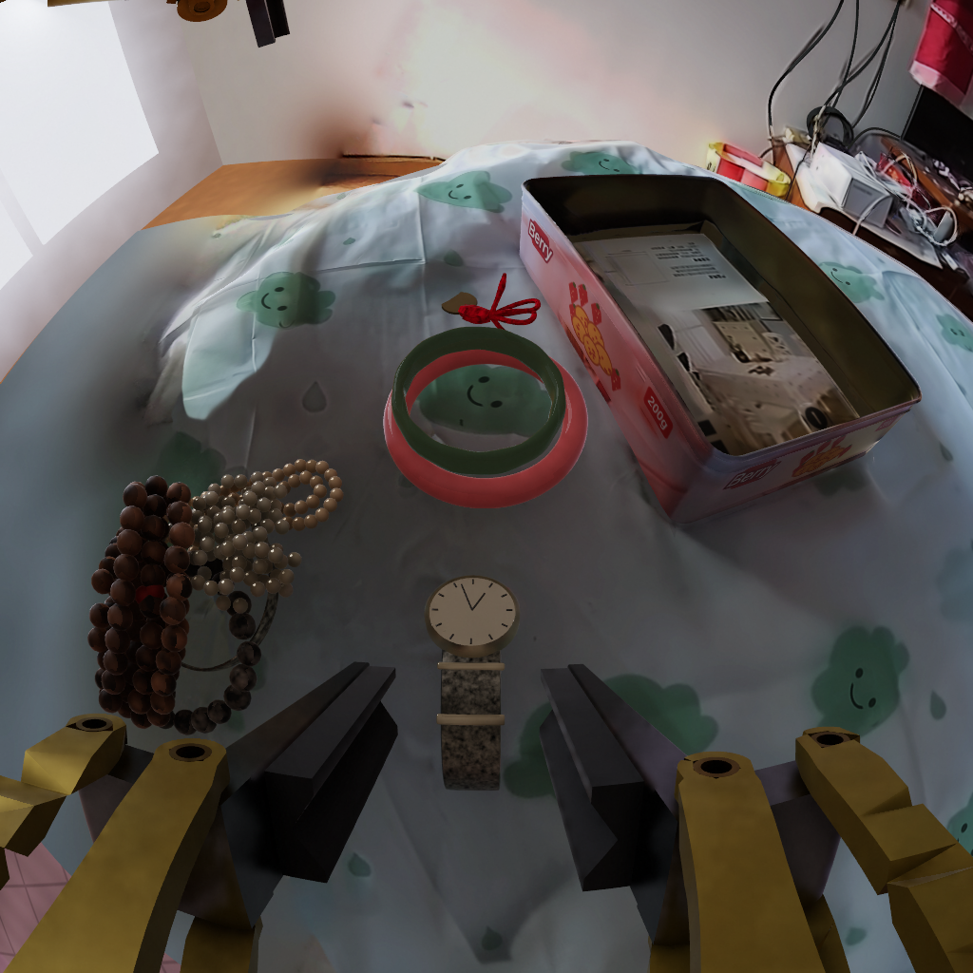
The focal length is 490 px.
The distance of the dark bead bracelet at column 249, row 652 from the open tin box at column 845, row 348 is about 0.313 m.
The green bangle at column 534, row 362 has a width of 0.067 m.
Looking at the cream-gold bead necklace at column 298, row 524 and the open tin box, what sits nearer the lens is the cream-gold bead necklace.
The direct distance between the wristwatch at column 480, row 615 and the green bangle at column 534, row 362 works out to 0.114 m.
